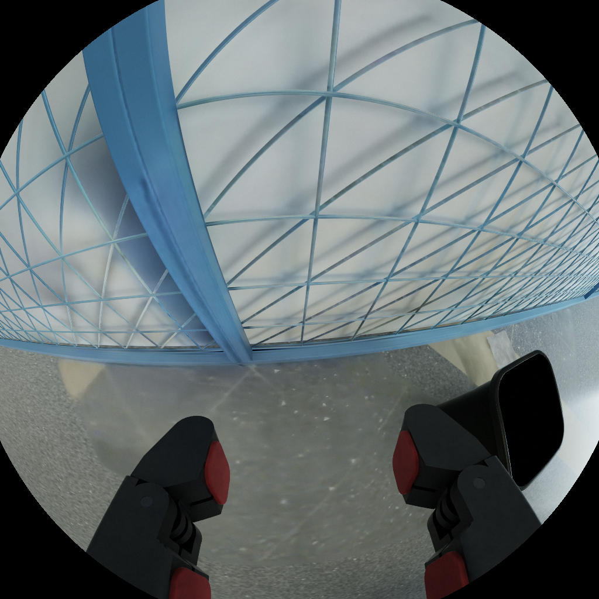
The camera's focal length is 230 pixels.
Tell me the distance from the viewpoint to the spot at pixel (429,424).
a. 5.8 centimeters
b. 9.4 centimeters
b. 9.4 centimeters

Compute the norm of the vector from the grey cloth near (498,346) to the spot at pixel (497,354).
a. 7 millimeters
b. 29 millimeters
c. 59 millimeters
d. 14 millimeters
b. 29 millimeters

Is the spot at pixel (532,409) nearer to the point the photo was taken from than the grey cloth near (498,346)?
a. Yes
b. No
a. Yes

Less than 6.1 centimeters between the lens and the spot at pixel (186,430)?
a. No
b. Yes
a. No

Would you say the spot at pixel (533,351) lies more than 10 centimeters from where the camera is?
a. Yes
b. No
a. Yes

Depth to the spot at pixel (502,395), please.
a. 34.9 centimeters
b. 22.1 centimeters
a. 34.9 centimeters

